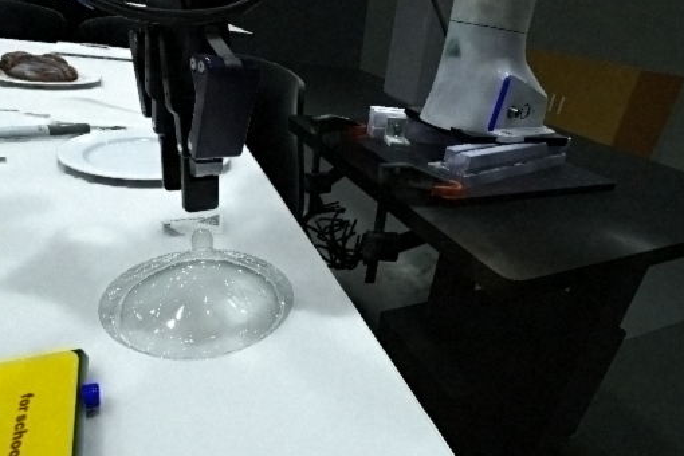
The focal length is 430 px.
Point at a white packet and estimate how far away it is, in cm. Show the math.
Position in the image: (209, 223)
Edge pixels: (173, 228), (222, 223)
Apparent size = sqrt((222 - 173)^2 + (228 - 223)^2) = 49 px
True size: about 4.3 cm
Depth = focal length * true size / apparent size = 430 * 4.3 / 49 = 37.7 cm
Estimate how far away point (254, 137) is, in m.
1.156
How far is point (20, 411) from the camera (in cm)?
19.6
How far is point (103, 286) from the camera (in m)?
0.310
